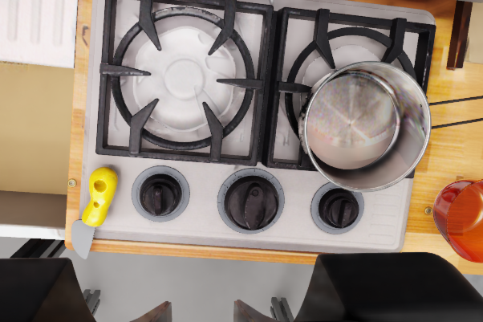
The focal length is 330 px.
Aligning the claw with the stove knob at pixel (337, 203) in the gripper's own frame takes 11.7 cm to the right and 4.7 cm down.
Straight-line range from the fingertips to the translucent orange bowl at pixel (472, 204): 30.9 cm.
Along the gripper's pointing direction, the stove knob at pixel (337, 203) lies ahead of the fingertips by 13.8 cm.
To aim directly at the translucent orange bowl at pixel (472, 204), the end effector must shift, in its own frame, down.
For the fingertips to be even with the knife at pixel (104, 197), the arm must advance 13.1 cm.
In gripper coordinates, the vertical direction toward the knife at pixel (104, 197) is down.
